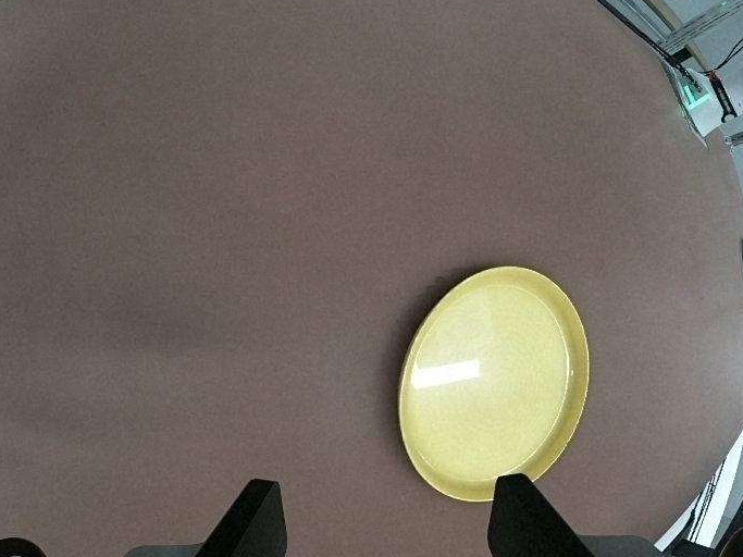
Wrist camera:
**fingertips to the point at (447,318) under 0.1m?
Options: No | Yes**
No

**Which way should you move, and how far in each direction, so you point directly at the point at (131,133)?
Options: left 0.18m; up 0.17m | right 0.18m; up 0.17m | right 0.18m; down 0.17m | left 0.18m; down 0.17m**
left 0.18m; up 0.17m

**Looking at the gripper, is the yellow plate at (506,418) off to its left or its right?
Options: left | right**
right

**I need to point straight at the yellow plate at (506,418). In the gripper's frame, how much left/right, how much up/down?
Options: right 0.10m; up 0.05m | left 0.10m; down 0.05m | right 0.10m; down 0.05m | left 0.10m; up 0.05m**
right 0.10m; down 0.05m

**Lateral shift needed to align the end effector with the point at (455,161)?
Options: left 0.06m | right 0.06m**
right 0.06m

